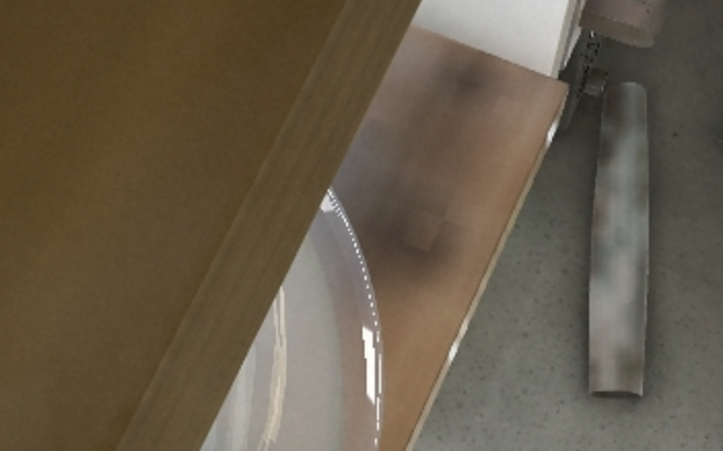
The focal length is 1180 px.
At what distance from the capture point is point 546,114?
1.710ft

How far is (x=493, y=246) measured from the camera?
500 millimetres

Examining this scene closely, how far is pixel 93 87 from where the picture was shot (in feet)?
0.45

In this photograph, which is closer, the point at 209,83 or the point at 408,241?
the point at 209,83

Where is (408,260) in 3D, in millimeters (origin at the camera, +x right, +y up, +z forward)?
(20, -15, 498)

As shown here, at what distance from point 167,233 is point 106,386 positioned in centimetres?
1.8

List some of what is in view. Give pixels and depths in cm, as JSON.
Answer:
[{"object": "white roll", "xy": [612, 309], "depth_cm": 100.0}]

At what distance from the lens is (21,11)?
14.0 cm

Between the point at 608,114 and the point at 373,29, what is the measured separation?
0.94 metres

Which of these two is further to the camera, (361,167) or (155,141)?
(361,167)

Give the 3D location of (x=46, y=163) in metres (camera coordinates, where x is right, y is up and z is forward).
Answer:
(-0.036, 0.007, 0.133)

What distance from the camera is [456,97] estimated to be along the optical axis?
0.53 m

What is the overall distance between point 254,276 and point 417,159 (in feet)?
1.21

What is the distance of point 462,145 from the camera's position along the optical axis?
0.52 metres

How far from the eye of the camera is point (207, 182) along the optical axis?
132 mm

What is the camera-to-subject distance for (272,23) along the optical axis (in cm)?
13.9

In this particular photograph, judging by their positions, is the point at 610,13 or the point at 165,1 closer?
the point at 165,1

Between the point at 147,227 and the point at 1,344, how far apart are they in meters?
0.02
